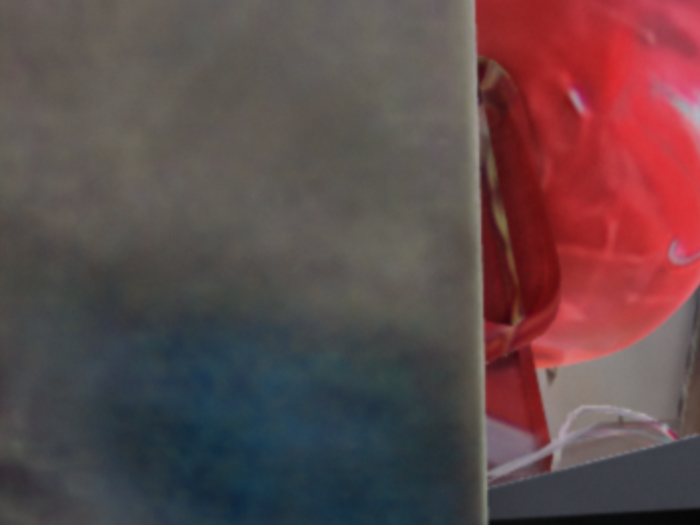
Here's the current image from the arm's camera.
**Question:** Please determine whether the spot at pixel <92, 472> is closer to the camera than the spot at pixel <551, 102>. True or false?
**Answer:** True.

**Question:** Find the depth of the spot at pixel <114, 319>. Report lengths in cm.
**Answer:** 13.3

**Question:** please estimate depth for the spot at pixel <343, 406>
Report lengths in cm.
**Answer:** 13.5

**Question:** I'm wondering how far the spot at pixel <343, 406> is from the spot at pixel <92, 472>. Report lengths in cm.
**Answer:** 3.0

